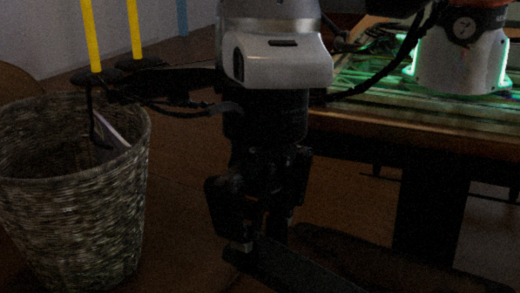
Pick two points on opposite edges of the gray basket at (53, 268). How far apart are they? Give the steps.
Physical size ≈ 33.8 cm
Edges: (44, 287), (58, 91)
Size in the image = √((58 − 44)² + (287 − 91)²) = 196 px
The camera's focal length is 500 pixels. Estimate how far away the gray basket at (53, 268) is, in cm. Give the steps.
Distance from the camera = focal length × physical size ÷ size in the image = 500 × 33.8 ÷ 196 = 86.2 cm
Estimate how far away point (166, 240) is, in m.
0.971
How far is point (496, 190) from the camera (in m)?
2.044
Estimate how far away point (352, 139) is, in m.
0.890
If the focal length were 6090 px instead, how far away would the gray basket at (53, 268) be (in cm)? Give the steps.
Distance from the camera = focal length × physical size ÷ size in the image = 6090 × 33.8 ÷ 196 = 1050.2 cm
